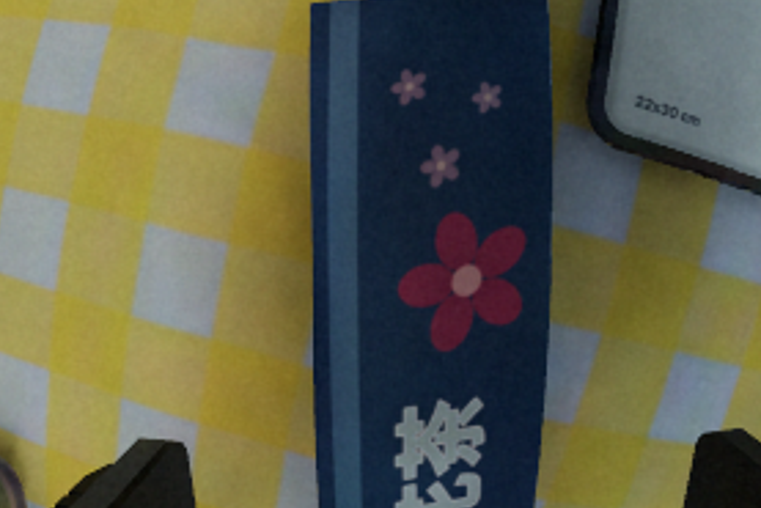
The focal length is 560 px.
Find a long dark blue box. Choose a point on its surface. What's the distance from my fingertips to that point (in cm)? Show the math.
Where the fingertips would meet: pixel (446, 482), depth ≈ 9.1 cm
Long dark blue box: pixel (449, 270), depth ≈ 11.5 cm
Ahead = object depth − fingertip depth = 11.5 − 9.1 = 2.4 cm
Right of the fingertips ≈ 0.2 cm
Down from the fingertips ≈ -3.6 cm
Distance = √(ahead² + right² + down²) = √(2.4² + 0.2² + (-3.6)²) = 4.3 cm
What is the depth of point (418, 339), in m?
0.12
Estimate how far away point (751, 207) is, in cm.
15.3
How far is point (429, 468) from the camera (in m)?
0.12
